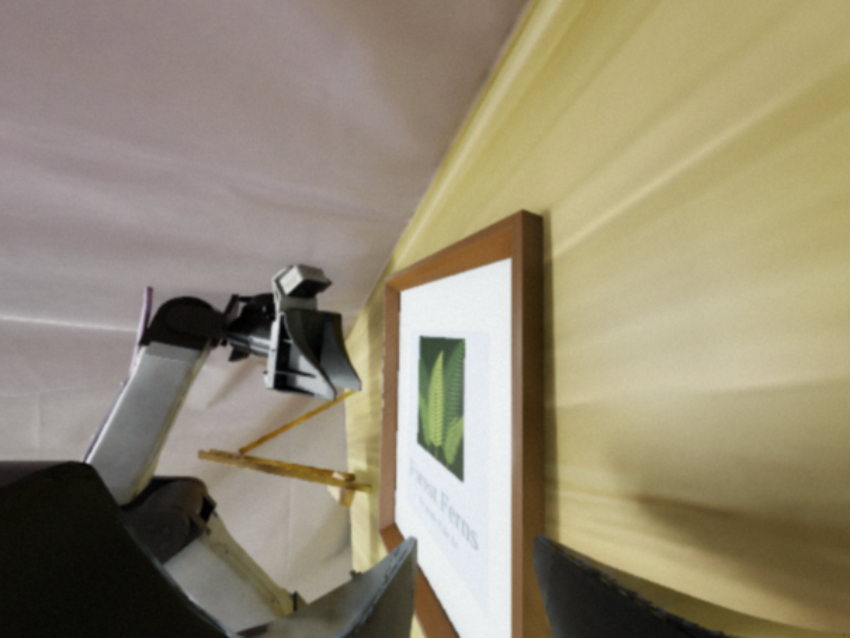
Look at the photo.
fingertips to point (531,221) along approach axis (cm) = 7.9
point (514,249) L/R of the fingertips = right
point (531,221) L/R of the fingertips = right
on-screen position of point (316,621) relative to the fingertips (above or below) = below
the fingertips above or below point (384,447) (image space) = below
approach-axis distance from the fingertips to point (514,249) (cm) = 7.5
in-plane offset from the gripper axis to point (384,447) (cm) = 9.1 to the left; 13.1 down
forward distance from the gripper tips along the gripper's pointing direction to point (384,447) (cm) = 21.5
